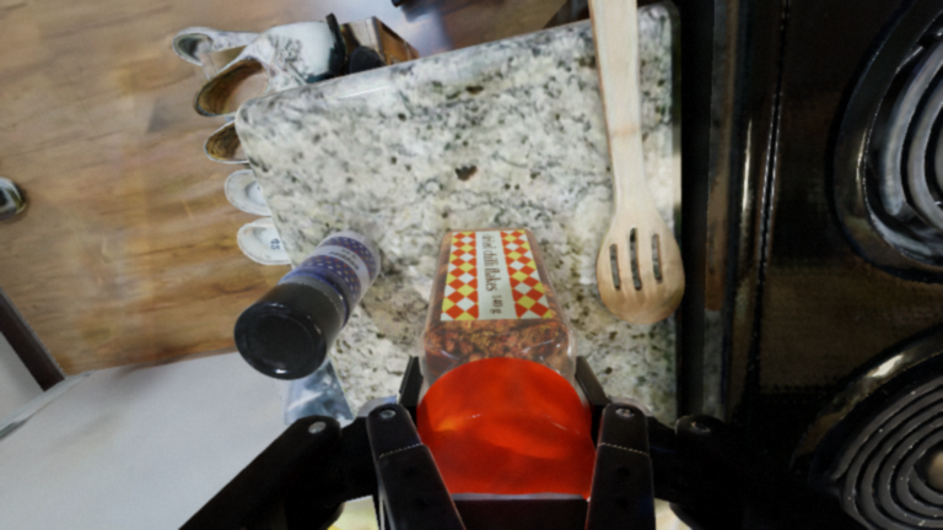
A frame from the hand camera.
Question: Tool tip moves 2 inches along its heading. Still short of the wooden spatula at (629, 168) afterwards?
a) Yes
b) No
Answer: a

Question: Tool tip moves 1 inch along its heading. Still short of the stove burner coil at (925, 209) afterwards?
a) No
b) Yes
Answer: b

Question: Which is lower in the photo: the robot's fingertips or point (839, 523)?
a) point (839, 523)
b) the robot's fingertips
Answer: a

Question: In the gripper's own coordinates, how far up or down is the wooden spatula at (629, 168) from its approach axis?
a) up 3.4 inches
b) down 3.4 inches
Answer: a

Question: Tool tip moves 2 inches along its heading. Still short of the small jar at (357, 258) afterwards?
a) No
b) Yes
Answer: b

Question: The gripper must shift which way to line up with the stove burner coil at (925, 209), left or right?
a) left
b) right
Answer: b

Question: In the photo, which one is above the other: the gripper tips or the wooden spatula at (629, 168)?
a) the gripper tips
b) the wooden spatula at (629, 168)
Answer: b

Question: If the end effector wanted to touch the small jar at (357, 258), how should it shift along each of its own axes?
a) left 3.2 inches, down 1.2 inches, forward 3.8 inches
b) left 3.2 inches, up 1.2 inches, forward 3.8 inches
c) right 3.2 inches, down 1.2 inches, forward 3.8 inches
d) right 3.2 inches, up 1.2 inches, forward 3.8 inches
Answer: b

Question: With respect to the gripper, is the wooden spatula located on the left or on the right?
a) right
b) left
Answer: a

